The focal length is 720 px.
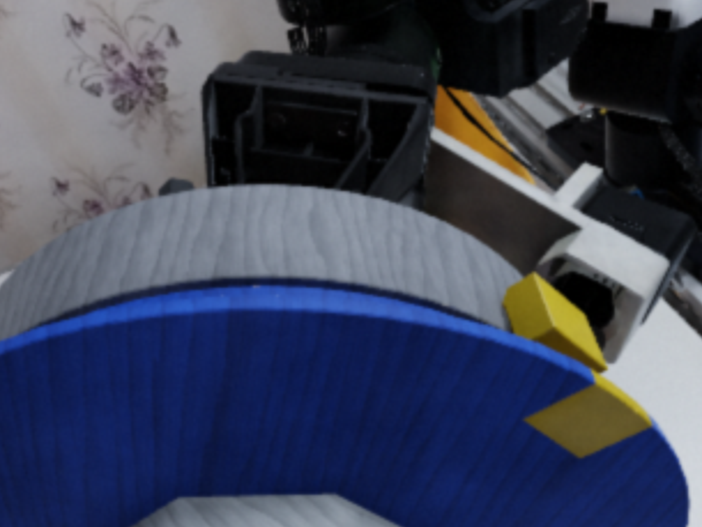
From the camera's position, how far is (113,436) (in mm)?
119

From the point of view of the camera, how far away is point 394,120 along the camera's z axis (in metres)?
0.207

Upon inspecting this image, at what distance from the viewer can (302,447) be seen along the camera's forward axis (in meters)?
0.126

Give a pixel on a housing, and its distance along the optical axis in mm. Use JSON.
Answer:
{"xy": [387, 249], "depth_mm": 134}

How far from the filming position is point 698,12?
0.467 m

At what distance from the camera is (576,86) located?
1.704 ft

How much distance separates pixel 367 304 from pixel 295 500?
0.051m

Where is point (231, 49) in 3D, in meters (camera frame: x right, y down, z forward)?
(-0.130, -0.226, 0.758)

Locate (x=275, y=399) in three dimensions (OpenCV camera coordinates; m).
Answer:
(-0.013, 0.022, 0.116)

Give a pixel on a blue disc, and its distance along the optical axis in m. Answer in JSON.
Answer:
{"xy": [222, 429], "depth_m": 0.120}

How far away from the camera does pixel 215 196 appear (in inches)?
5.38

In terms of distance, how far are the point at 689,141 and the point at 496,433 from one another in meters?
0.474

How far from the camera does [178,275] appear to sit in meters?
0.121

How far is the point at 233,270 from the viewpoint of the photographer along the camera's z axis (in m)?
0.122
